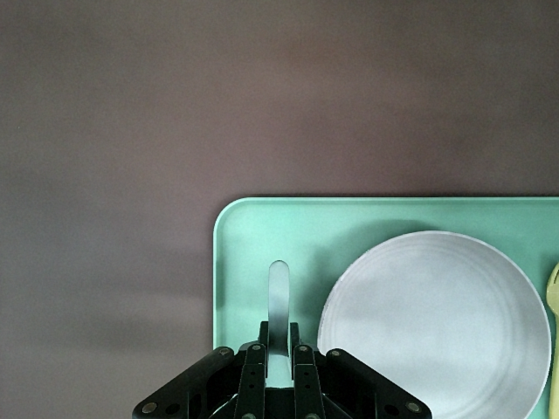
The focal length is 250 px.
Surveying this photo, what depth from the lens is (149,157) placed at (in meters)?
0.250

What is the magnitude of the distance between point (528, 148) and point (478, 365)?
0.214 metres

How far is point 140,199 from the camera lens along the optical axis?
25.0cm

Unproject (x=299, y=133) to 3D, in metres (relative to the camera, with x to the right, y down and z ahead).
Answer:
(0.019, -0.075, 0.249)

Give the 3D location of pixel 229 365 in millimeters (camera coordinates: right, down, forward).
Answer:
(-29, 90, 146)

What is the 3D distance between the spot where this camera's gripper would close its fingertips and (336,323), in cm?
6.5

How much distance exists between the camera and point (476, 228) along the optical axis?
9.58 inches

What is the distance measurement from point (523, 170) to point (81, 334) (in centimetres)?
46.4

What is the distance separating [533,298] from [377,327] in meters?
0.131

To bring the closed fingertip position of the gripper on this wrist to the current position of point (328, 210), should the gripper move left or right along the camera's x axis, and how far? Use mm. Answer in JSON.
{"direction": "right", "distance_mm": 49}

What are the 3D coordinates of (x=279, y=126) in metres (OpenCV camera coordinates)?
(0.000, -0.082, 0.249)

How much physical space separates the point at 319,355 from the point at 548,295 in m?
0.242

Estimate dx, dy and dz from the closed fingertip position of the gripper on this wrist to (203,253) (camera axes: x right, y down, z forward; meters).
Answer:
(-0.075, -0.054, 0.049)

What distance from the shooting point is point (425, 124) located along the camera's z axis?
0.248 metres

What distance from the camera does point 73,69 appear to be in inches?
9.87

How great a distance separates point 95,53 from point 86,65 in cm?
1.4

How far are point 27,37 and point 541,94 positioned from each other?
511mm

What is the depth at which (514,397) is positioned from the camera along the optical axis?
0.733 ft

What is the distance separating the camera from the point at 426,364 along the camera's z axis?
236 mm

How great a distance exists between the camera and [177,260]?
0.250 m

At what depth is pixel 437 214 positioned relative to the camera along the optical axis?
244 mm

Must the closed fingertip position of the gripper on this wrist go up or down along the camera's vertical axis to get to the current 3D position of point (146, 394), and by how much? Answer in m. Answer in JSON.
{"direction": "down", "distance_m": 0.085}
